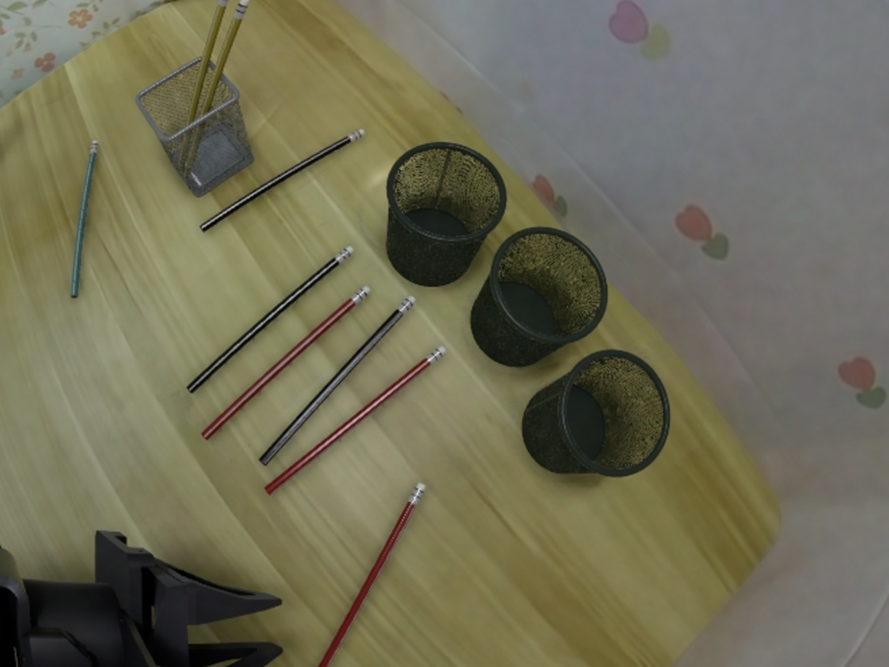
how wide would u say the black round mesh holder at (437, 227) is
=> 8.3 cm
